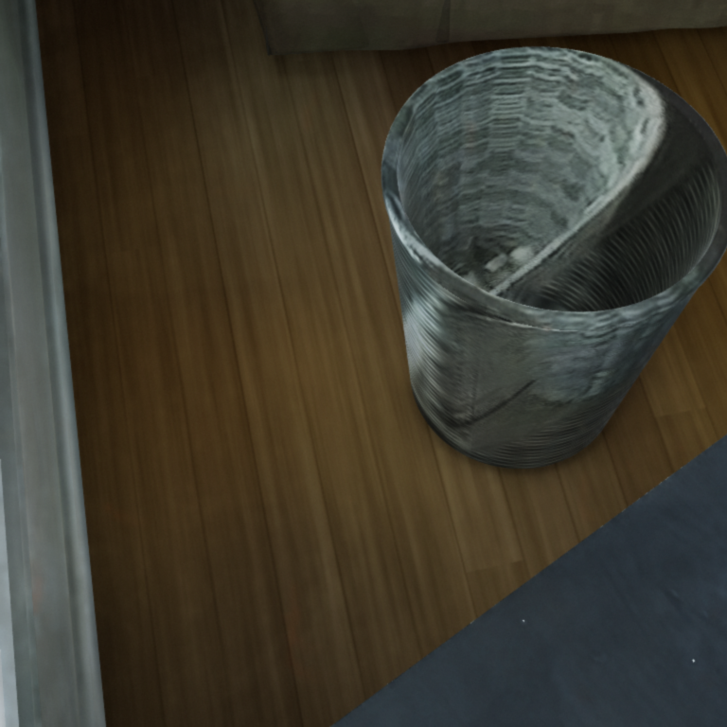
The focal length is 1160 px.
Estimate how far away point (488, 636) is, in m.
0.596
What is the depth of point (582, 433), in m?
1.085
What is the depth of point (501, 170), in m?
1.075
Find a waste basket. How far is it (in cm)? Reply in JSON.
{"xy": [530, 240], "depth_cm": 116.4}
